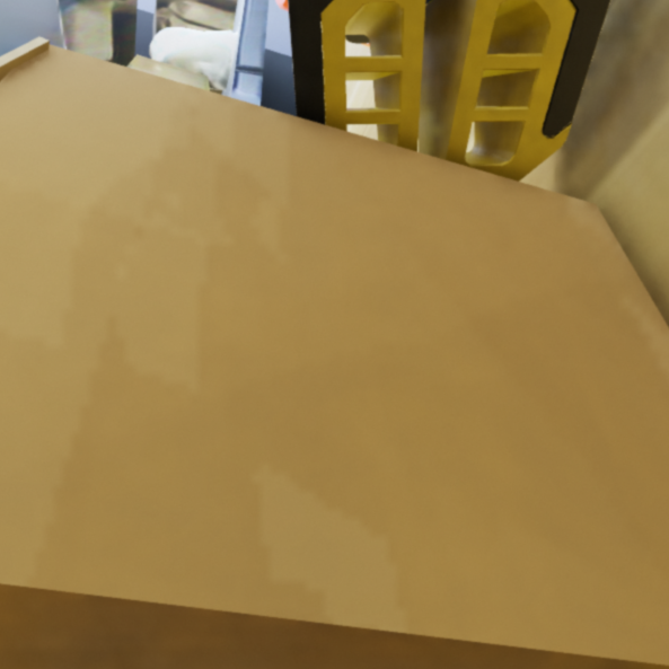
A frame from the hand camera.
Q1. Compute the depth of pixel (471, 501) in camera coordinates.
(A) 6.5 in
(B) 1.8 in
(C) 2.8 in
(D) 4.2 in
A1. C

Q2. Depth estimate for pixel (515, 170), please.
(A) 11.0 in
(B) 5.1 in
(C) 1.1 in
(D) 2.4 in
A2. B

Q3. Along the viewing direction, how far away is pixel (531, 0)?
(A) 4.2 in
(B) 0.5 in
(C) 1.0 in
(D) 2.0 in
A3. A

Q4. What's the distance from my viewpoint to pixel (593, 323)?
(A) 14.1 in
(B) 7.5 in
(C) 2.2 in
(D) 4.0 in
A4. D

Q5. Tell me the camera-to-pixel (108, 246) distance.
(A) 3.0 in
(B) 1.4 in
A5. A

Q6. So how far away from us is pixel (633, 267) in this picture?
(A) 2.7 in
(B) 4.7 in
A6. B

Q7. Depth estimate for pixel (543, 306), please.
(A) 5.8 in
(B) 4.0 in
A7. B

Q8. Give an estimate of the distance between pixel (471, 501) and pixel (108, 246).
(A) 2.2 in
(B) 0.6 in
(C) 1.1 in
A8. A

